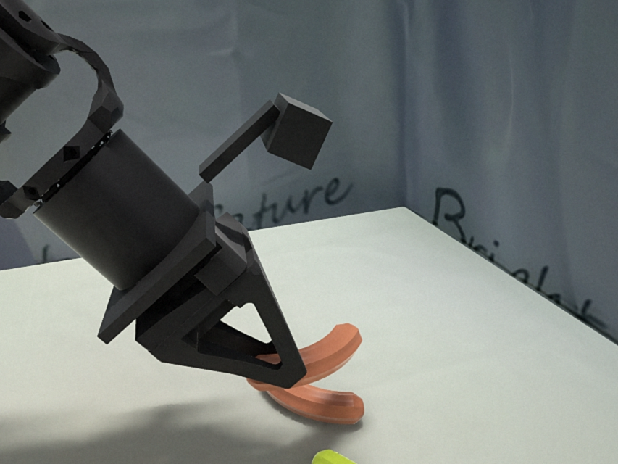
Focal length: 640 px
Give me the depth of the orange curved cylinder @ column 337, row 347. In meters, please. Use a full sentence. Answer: The orange curved cylinder @ column 337, row 347 appears at a camera distance of 0.357 m.
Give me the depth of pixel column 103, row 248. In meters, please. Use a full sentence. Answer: Pixel column 103, row 248 appears at a camera distance of 0.286 m.
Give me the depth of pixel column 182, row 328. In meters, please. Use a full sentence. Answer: Pixel column 182, row 328 appears at a camera distance of 0.296 m.
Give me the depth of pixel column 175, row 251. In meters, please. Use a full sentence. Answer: Pixel column 175, row 251 appears at a camera distance of 0.286 m.
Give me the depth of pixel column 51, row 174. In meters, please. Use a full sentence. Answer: Pixel column 51, row 174 appears at a camera distance of 0.268 m.
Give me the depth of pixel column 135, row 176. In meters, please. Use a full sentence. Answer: Pixel column 135, row 176 appears at a camera distance of 0.287 m.
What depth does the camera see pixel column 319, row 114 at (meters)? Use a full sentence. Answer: Pixel column 319, row 114 is at a depth of 0.299 m.
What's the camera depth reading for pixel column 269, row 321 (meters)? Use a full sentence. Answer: The camera's distance to pixel column 269, row 321 comes out to 0.314 m.
